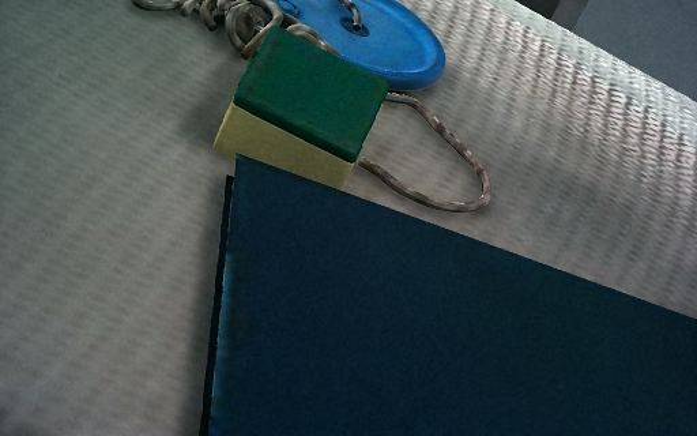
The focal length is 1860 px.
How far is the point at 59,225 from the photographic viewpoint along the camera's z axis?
0.759 meters

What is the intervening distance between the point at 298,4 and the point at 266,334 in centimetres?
32.3

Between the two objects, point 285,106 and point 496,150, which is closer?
point 285,106

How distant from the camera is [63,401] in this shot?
0.670 metres

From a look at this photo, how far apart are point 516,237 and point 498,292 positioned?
0.084 metres

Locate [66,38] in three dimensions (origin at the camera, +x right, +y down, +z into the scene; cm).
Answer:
(-13.5, -8.5, 88.8)

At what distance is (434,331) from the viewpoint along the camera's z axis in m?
0.782

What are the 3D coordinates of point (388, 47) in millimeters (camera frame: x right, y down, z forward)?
(22, -93, 1012)

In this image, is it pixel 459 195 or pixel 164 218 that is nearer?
pixel 164 218

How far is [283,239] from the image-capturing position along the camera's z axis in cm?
79.3

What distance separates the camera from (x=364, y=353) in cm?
74.7

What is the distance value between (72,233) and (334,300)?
11.0 cm

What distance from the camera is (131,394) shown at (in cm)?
68.9

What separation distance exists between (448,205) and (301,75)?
0.094 m

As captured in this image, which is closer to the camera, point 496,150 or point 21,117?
point 21,117

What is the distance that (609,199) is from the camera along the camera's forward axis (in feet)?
3.233

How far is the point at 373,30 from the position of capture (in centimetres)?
102.1
